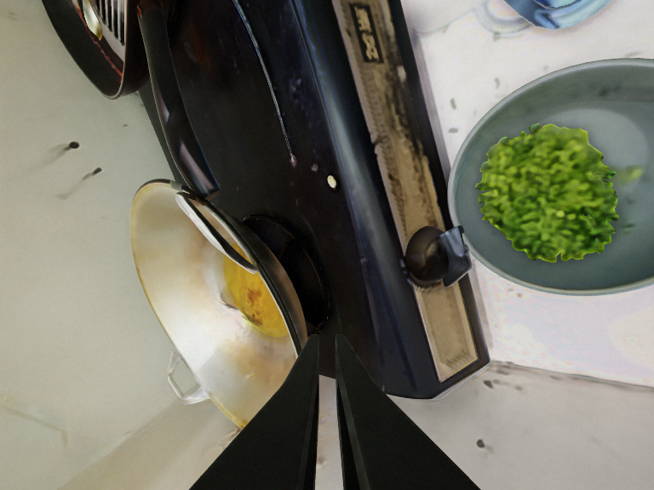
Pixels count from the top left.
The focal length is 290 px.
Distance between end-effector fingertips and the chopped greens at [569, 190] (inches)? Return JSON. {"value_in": 10.0}
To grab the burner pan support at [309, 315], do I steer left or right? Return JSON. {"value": "left"}
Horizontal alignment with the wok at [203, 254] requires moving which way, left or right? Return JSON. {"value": "left"}
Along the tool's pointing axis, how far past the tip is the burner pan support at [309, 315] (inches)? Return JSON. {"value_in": 7.6}
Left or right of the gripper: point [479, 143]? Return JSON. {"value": "right"}
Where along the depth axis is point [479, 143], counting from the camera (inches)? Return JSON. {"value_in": 10.0}
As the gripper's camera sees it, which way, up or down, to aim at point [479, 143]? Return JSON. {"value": "up"}
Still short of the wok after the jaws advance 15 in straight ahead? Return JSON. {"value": false}
